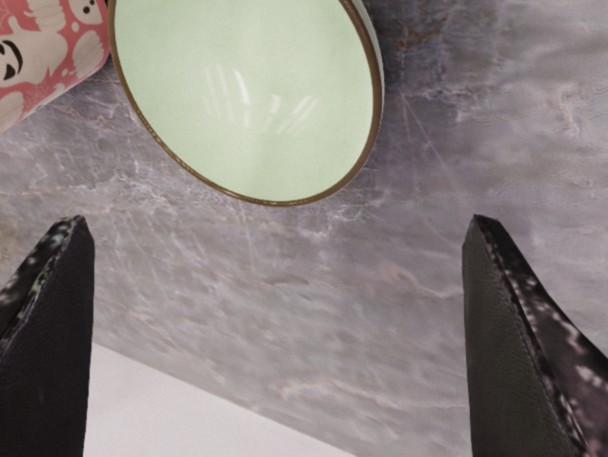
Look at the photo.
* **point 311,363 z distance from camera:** 43 centimetres
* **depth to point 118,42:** 23 centimetres
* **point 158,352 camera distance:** 54 centimetres
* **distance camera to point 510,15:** 21 centimetres
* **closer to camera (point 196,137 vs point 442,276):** point 196,137
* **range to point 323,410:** 47 centimetres
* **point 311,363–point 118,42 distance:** 30 centimetres
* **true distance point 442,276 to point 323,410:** 22 centimetres
